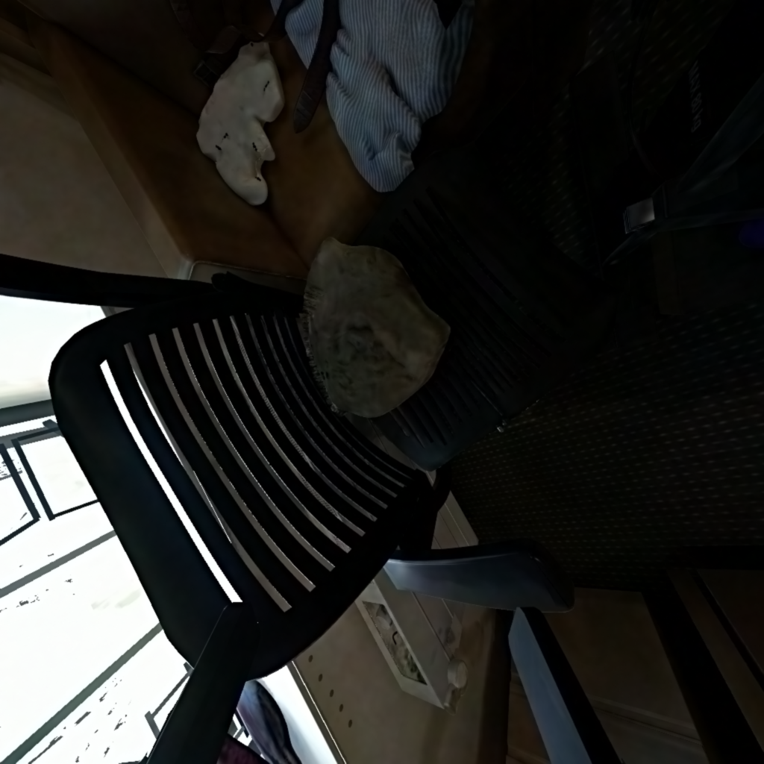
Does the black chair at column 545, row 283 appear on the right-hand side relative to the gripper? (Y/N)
Y
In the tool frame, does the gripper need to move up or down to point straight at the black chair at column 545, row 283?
up
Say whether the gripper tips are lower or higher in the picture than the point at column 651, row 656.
higher
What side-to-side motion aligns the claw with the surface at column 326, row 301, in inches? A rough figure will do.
left: 4 in
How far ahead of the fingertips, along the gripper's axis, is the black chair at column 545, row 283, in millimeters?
294 mm
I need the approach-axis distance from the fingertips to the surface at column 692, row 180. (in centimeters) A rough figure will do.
8 cm
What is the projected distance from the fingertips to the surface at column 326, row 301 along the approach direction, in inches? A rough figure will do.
15 in
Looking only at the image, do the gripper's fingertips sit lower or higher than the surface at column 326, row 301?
lower
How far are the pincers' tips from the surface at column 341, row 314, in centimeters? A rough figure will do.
38 cm
